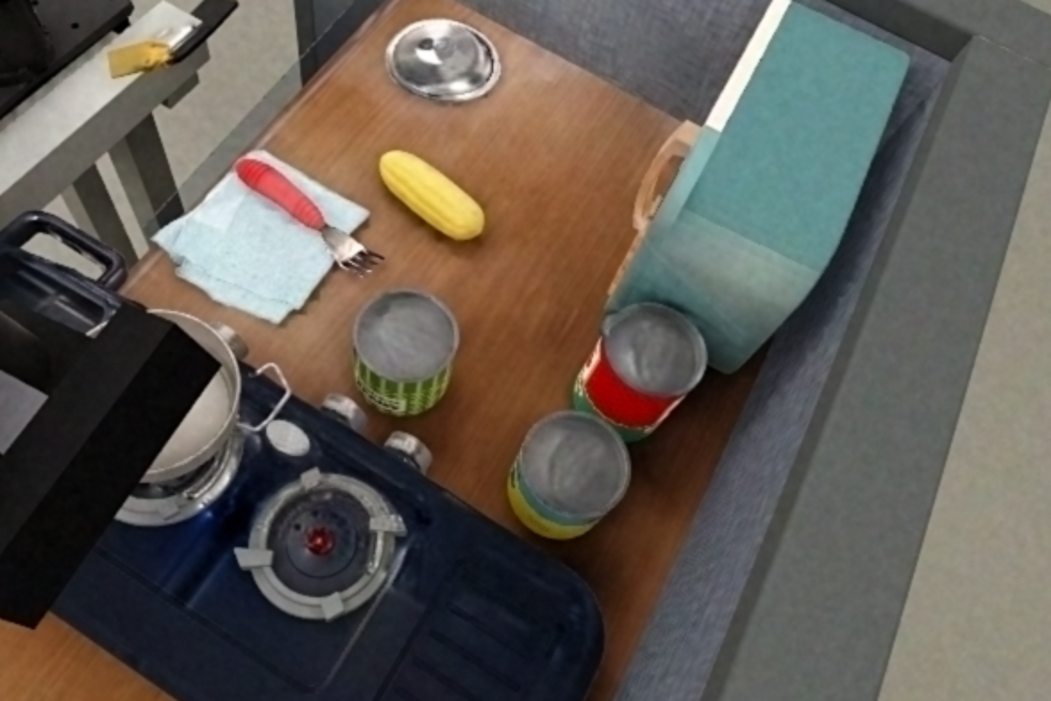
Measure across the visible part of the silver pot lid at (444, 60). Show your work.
True span ~ 9.4 cm
Edges: (386, 60), (500, 60)
Apparent span = 500 - 386 = 114 px
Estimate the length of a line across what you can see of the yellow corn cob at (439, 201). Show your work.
True span ~ 9.2 cm
Edges: (382, 156), (479, 233)
Apparent span = sqrt((479 - 382)**2 + (233 - 156)**2) = 124 px
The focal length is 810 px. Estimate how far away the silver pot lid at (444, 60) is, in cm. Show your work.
Distance from the camera = focal length * true span / apparent span = 810 * 9.4 / 114 = 66.8 cm
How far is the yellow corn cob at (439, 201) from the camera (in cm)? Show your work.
Distance from the camera = focal length * true span / apparent span = 810 * 9.2 / 124 = 60.1 cm
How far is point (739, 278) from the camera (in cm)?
44.9
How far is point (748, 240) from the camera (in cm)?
43.7
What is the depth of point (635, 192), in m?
0.625
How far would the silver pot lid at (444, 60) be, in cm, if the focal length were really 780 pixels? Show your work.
Distance from the camera = focal length * true span / apparent span = 780 * 9.4 / 114 = 64.3 cm
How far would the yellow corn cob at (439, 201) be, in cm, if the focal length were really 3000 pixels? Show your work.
Distance from the camera = focal length * true span / apparent span = 3000 * 9.2 / 124 = 222.6 cm
